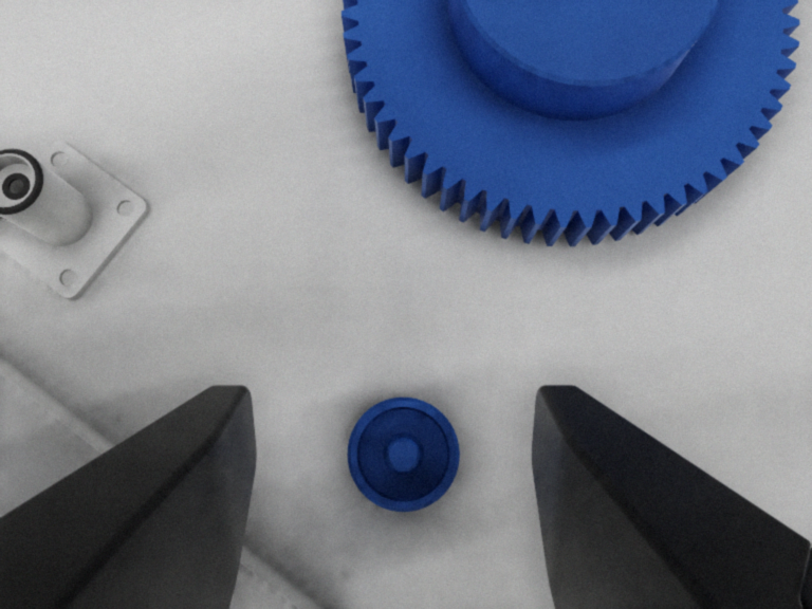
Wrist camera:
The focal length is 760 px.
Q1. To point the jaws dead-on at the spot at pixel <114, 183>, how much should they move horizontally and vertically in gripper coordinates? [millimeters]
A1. 40 millimeters left, 20 millimeters up

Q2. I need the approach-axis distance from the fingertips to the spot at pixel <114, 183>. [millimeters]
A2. About 33 millimeters

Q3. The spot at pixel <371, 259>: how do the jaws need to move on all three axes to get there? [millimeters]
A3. 4 millimeters left, 10 millimeters up, 28 millimeters forward

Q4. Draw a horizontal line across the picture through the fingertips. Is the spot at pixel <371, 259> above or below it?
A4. Above

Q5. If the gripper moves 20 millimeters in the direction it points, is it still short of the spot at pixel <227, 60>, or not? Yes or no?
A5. Yes

